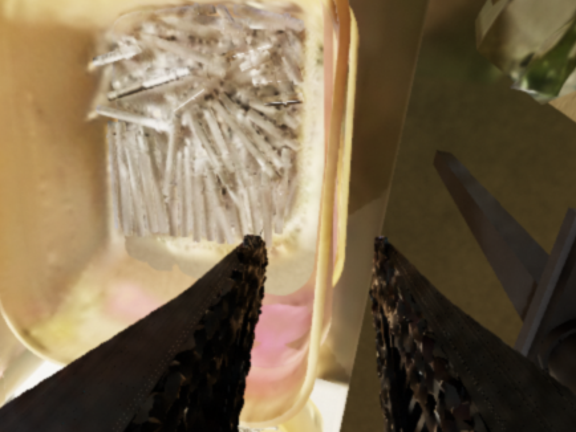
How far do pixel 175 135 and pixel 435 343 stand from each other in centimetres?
16.5

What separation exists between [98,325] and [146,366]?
15.9cm

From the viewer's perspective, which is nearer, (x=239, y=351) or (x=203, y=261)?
(x=239, y=351)

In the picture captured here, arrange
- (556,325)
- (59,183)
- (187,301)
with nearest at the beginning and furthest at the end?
1. (187,301)
2. (59,183)
3. (556,325)

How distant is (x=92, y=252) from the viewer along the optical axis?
7.99 inches

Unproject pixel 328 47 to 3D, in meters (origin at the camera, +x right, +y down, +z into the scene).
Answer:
(0.015, -0.061, 0.115)

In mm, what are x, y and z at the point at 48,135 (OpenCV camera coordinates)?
(-111, -39, 170)

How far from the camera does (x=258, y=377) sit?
0.519 ft

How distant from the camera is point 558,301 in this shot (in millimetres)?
229

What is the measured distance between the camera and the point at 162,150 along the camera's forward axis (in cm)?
19.2

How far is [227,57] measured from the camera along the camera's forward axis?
0.158 m

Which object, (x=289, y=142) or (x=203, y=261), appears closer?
(x=289, y=142)

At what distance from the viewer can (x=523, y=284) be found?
0.309 metres

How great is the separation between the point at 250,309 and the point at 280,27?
0.123 metres

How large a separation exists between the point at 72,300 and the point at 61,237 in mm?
32

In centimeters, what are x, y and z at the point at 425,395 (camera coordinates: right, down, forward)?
(2.3, 2.9, 5.5)

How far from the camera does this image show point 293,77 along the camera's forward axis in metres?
0.150

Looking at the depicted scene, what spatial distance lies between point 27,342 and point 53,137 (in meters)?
0.095

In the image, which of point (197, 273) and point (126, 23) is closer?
point (126, 23)

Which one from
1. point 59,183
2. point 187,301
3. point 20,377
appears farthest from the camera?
point 20,377

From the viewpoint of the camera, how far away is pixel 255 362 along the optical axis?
16.4 cm

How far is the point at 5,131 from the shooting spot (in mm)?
157
